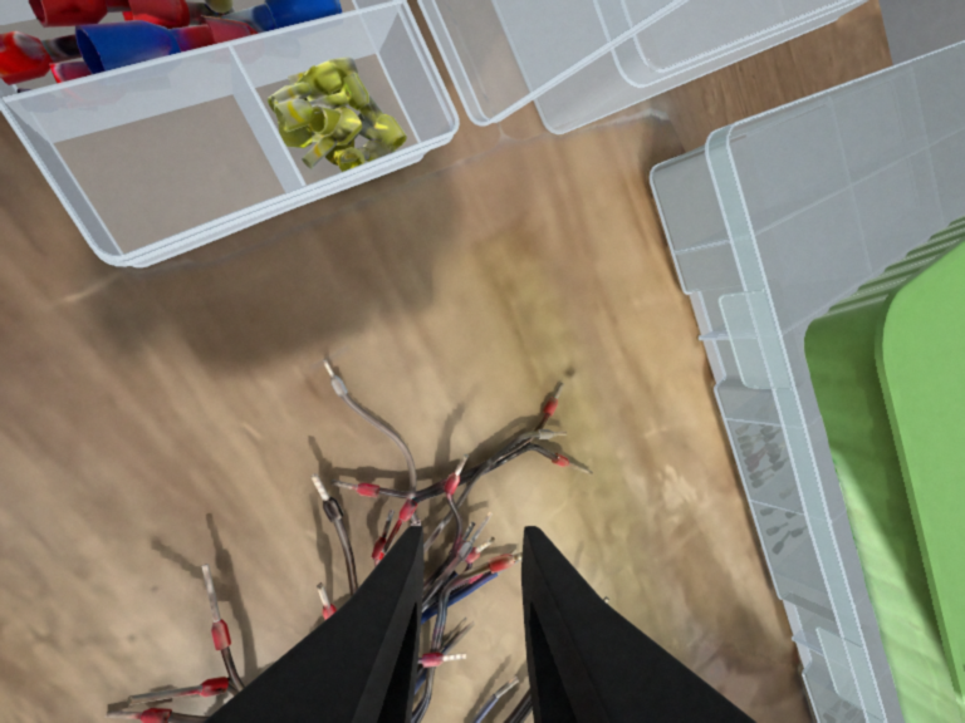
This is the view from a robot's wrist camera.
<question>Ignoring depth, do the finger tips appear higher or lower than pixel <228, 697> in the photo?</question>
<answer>higher</answer>
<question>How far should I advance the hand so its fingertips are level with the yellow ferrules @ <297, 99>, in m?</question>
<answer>0.074 meters</answer>
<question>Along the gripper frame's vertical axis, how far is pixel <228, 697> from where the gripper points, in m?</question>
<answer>0.071 meters down</answer>
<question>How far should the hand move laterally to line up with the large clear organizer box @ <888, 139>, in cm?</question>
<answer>18.9 centimeters right</answer>
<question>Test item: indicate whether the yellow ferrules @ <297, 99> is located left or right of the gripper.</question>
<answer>left</answer>
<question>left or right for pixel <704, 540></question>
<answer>right</answer>
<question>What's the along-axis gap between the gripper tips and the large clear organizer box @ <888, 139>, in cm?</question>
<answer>15.9 centimeters</answer>
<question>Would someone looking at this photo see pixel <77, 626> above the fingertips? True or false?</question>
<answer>false</answer>
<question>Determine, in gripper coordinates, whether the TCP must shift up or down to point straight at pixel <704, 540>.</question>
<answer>down</answer>
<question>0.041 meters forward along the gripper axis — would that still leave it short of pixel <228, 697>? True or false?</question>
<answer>false</answer>
